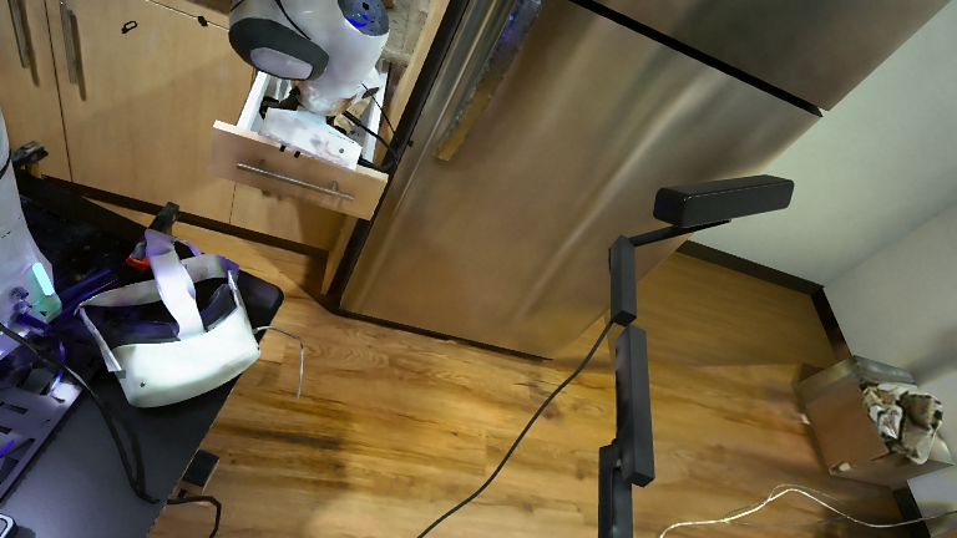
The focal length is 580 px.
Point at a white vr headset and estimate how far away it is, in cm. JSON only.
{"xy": [168, 368], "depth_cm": 69.6}
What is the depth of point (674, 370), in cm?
227.9
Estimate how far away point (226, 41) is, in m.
1.237
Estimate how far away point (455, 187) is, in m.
1.339
